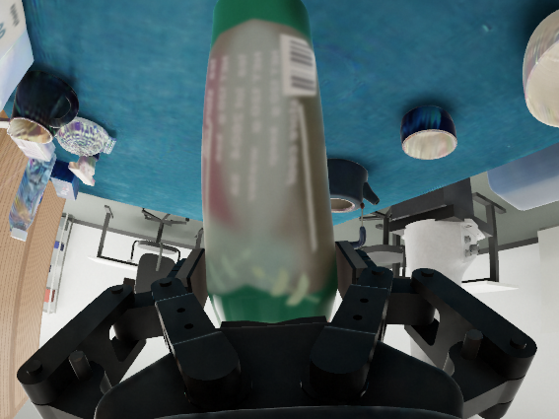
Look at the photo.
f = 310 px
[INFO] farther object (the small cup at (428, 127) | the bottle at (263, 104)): The small cup
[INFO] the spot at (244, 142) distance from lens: 12 centimetres
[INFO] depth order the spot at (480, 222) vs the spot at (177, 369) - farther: The spot at (480, 222)
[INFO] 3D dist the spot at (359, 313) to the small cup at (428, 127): 25 centimetres
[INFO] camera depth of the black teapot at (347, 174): 41 centimetres
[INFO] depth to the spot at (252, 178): 12 centimetres
